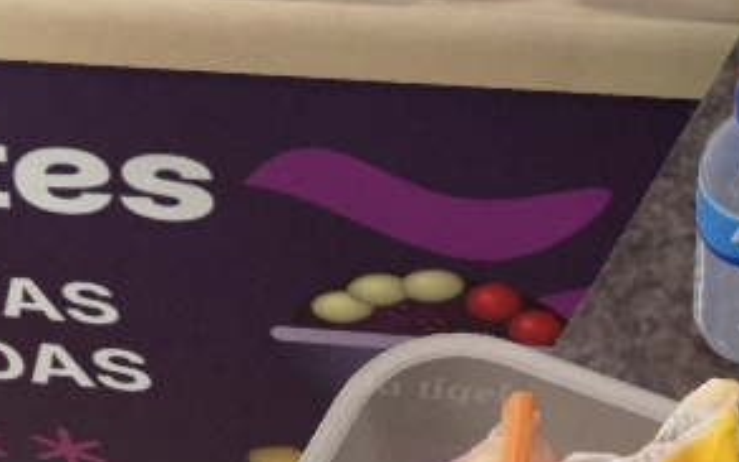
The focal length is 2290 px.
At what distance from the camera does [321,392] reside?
183.9 cm

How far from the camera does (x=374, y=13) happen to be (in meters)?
1.470

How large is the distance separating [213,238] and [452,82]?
27.2cm

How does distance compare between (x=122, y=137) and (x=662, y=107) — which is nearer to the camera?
(x=662, y=107)

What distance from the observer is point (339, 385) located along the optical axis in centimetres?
182.6

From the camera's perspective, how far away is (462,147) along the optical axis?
1.565 meters

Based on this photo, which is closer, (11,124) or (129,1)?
(129,1)

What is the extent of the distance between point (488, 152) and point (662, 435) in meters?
0.608

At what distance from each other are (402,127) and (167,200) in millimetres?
205

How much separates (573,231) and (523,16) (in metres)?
0.220

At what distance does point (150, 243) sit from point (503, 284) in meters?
0.265

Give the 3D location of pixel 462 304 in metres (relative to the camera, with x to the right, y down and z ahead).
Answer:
(0.070, 0.054, 1.713)

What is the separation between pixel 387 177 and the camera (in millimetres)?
1604

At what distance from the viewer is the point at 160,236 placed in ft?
5.576

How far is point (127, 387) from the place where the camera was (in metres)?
1.876

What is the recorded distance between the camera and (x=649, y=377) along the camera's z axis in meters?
1.254

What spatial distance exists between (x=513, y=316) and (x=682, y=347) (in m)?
0.457

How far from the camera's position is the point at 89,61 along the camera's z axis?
154.5 centimetres

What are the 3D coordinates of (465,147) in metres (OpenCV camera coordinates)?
(0.065, -0.057, 1.565)

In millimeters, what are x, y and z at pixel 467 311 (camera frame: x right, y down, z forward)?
(74, 60, 1720)
